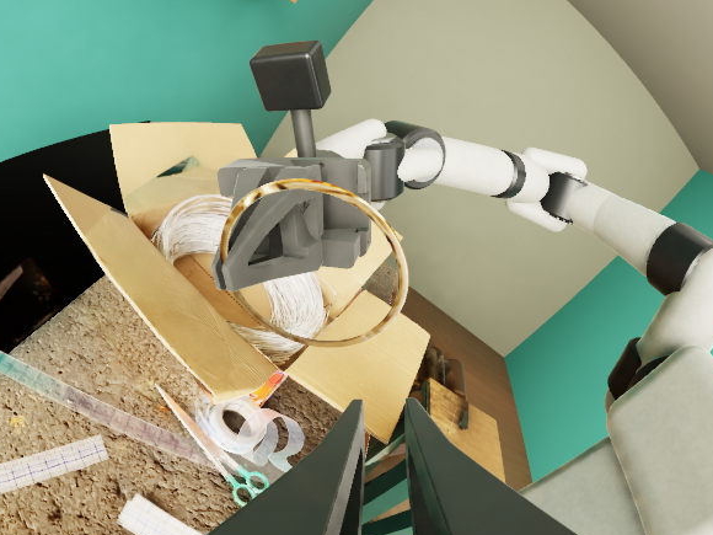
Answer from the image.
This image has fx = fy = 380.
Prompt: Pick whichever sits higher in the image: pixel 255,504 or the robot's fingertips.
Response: The robot's fingertips

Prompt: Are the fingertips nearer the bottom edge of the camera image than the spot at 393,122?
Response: Yes

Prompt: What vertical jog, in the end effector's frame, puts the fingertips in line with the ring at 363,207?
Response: Up: 52 mm

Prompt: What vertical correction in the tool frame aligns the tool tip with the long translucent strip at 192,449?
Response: Down: 223 mm

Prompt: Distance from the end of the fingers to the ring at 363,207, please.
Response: About 79 mm

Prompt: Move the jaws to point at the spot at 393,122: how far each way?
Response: Right: 13 mm / up: 94 mm

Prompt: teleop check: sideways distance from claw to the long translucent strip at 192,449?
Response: Left: 220 mm

